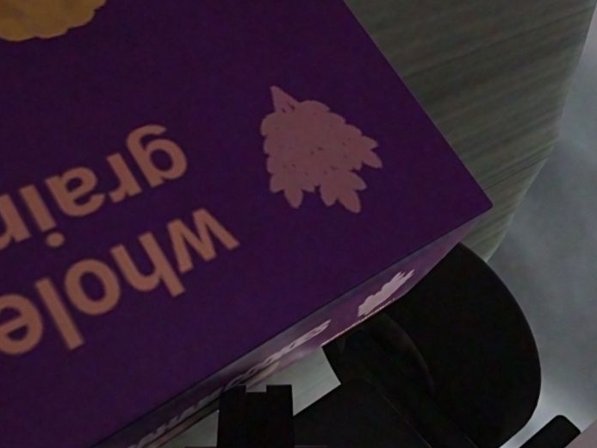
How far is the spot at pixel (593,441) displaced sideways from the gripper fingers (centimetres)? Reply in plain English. Compared with the fingertips, the spot at pixel (593,441) sits off to the side by 18.1 cm to the right.
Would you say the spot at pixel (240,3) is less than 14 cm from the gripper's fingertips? yes
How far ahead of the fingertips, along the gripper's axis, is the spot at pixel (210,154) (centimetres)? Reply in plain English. For the fingertips to be even with the spot at pixel (210,154), the arm must advance 2.7 cm.
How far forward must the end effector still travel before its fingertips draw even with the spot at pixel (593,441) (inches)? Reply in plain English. Moving straight along its axis, the tool tip reaches the level of the spot at pixel (593,441) after 3.9 in.
